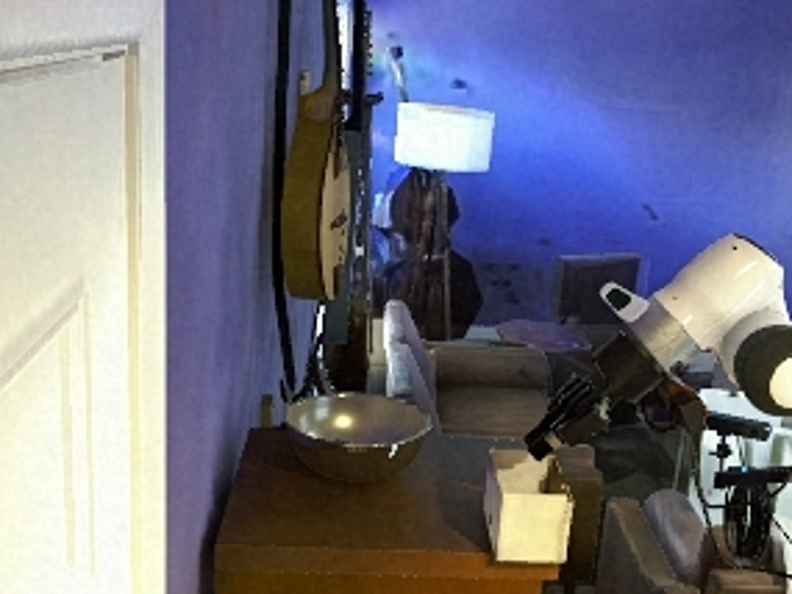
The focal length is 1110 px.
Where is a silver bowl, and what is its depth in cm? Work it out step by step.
Location: (373, 420)
Edges: (289, 437), (424, 437)
Span in pixels = 424 - 289 = 135 px
Actual span: about 17.3 cm
Depth = focal length * actual span / span in pixels = 1110 * 17.3 / 135 = 142.2 cm
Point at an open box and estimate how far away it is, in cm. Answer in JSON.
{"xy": [521, 512], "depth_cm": 127.7}
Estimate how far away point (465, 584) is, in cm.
132.2
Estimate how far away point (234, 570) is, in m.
1.281
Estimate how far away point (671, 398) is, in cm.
128.1
